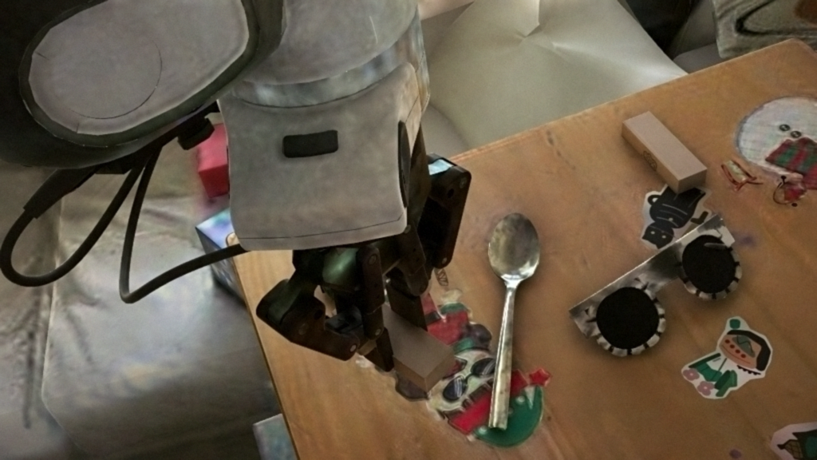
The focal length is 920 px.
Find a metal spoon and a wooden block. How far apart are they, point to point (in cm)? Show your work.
Metal spoon: pixel (511, 254), depth ≈ 64.7 cm
Wooden block: pixel (421, 367), depth ≈ 50.7 cm
Offset in the image plane ≈ 8.8 cm
Depth offset = 64.7 - 50.7 = 14.0 cm
Distance = √(offset in the image plane² + depth offset²) = √(8.8² + 14.0²) = 16.5 cm
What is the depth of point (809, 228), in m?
0.638
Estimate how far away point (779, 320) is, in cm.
58.9
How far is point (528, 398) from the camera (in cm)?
57.2
